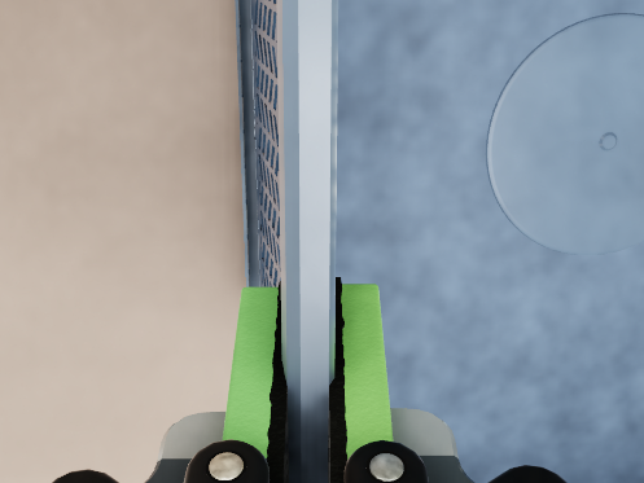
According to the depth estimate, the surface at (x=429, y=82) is 24.5 centimetres from the camera.
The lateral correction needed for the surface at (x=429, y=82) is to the right.
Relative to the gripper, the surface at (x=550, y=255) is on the right.
